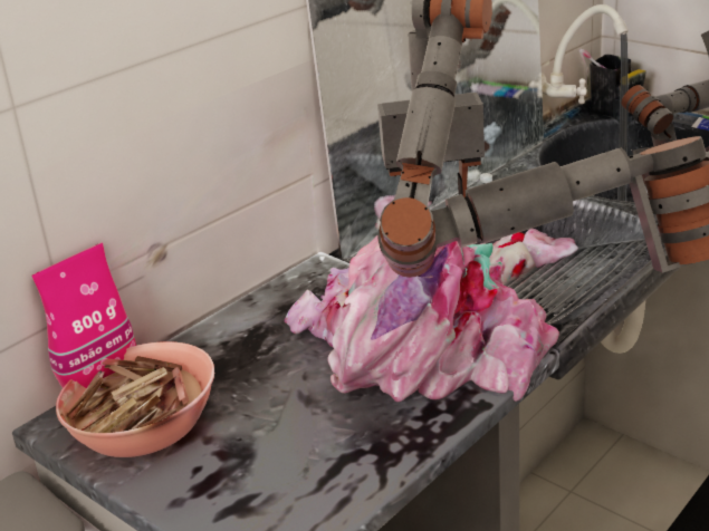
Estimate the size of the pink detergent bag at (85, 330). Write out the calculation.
Physical span ≈ 16.9 cm
Endpoints: (61, 261), (100, 371)
Span in pixels = √((100 − 61)² + (371 − 261)²) = 117 px
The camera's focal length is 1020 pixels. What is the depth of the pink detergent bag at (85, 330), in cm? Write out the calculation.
Depth = focal length × physical span ÷ span in pixels = 1020 × 16.9 ÷ 117 = 147.3 cm
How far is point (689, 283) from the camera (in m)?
2.553
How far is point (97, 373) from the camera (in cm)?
144.8
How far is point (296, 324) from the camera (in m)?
1.629
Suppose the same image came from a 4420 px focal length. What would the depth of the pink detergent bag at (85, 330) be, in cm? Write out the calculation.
Depth = focal length × physical span ÷ span in pixels = 4420 × 16.9 ÷ 117 = 638.4 cm
